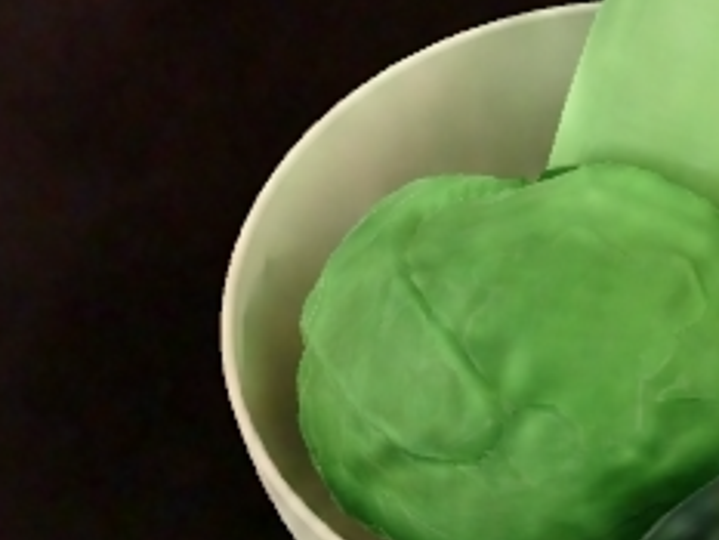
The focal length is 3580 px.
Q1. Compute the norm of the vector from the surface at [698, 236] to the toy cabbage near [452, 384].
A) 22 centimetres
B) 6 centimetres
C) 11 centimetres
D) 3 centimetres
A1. B)

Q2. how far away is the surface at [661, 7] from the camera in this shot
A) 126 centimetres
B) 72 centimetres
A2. B)

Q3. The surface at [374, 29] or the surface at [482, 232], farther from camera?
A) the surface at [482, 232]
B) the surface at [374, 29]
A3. B)

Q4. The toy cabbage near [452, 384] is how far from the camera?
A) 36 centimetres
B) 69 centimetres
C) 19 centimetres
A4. B)

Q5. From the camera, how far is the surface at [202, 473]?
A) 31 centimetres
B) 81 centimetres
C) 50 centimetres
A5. B)

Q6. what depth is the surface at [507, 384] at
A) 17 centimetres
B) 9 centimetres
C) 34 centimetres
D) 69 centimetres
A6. D)

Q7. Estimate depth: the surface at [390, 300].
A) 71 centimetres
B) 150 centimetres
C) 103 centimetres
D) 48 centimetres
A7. A)

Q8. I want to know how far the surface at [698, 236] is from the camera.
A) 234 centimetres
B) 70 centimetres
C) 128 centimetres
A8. B)

